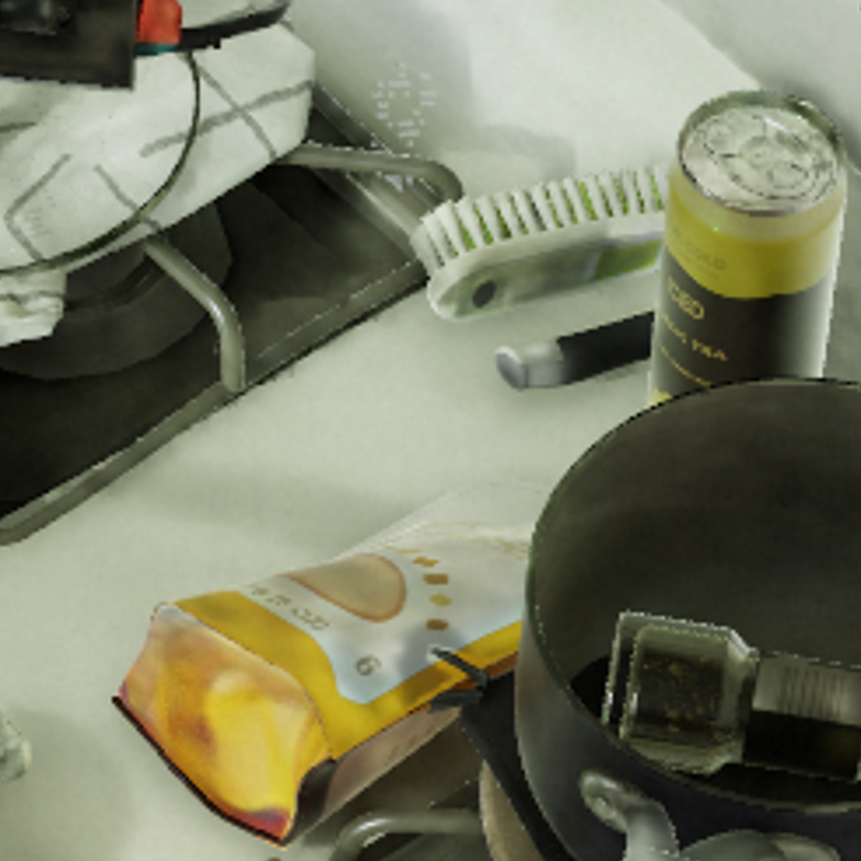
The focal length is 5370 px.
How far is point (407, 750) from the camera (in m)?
1.65
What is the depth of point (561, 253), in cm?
179.7
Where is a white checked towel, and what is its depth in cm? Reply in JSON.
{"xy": [253, 113], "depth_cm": 179.5}
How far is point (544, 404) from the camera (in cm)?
179.5
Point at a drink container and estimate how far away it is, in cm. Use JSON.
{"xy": [729, 183], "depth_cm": 166.8}
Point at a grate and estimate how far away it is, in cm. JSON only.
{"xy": [243, 376], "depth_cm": 177.3}
